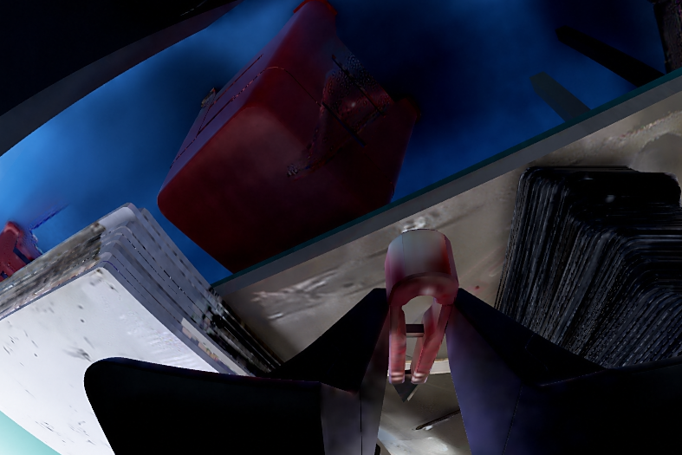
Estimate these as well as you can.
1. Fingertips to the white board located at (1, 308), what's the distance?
My estimate: 0.347 metres.
